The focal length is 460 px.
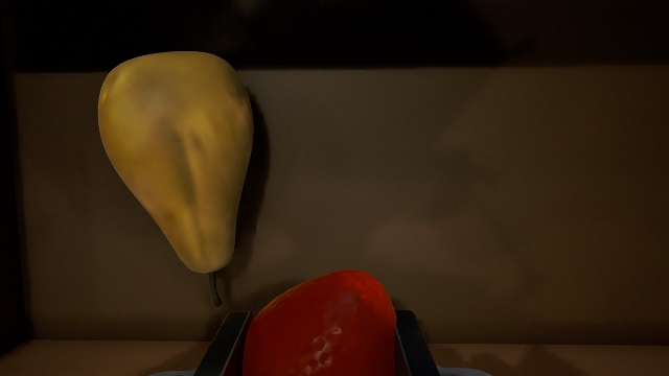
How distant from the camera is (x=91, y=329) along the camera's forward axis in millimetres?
248

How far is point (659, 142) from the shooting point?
0.229 metres

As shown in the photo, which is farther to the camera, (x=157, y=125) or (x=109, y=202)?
(x=109, y=202)

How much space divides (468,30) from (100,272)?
0.228 meters

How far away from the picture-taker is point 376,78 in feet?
0.752

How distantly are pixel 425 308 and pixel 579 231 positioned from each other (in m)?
0.088

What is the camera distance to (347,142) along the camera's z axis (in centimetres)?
23.3

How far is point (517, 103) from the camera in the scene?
0.229m

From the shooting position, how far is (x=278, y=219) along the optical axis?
23.9cm

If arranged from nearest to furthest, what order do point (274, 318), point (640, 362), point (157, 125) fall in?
1. point (274, 318)
2. point (157, 125)
3. point (640, 362)

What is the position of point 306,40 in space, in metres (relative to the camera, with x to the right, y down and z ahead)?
(-0.014, -0.074, 0.228)

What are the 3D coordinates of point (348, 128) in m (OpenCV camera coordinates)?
(0.007, -0.030, 0.232)

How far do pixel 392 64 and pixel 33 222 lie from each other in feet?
0.674

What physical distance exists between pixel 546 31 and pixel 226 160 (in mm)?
166

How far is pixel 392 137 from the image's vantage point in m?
0.232

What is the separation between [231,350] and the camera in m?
0.101

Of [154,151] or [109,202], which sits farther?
[109,202]
